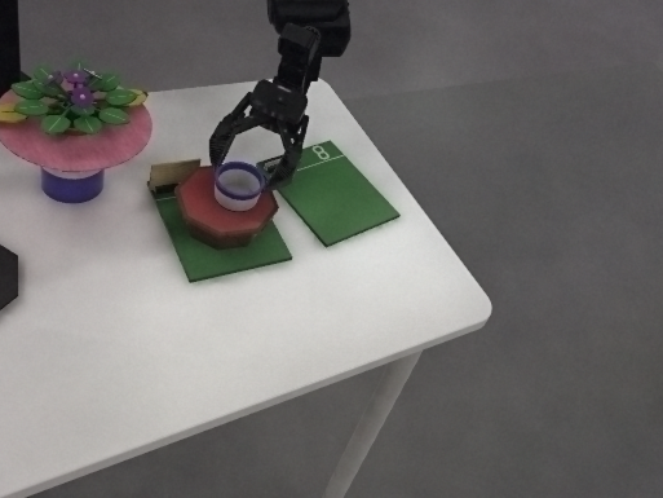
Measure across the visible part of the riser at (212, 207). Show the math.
True span ~ 13.5 cm
Edge pixels: (174, 191), (263, 229)
Span in the image = sqrt((263 - 174)**2 + (229 - 191)**2) = 97 px
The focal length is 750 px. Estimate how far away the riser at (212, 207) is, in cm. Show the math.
Distance = focal length * true span / span in the image = 750 * 13.5 / 97 = 104.4 cm
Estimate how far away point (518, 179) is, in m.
2.723
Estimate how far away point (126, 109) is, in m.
1.049
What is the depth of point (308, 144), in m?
1.293
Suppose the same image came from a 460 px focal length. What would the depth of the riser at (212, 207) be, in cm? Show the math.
Distance = focal length * true span / span in the image = 460 * 13.5 / 97 = 64.0 cm
